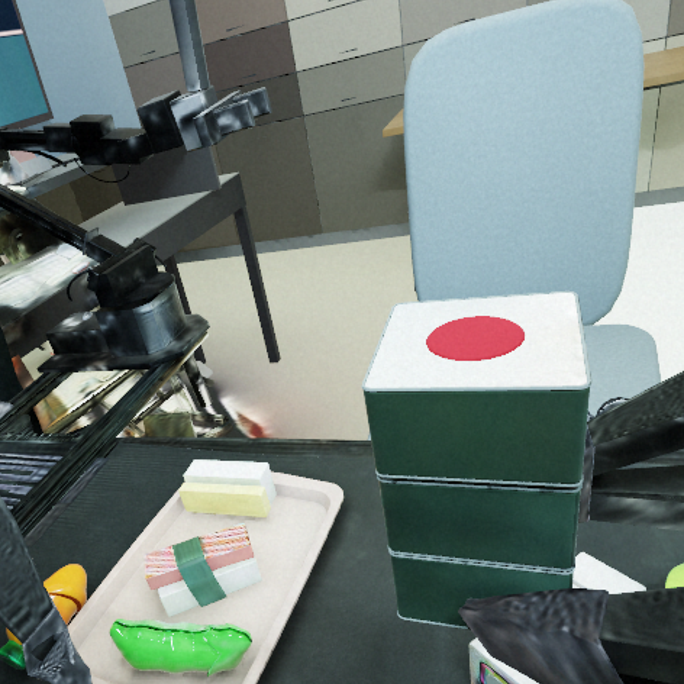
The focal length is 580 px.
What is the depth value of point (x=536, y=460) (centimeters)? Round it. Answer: 11cm.
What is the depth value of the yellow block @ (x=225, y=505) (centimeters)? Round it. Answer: 45cm.
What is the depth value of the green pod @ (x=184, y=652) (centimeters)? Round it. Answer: 32cm.
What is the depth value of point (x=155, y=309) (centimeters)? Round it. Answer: 73cm.
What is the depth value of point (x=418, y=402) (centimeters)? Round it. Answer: 11cm.
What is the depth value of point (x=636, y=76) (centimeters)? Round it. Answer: 95cm.
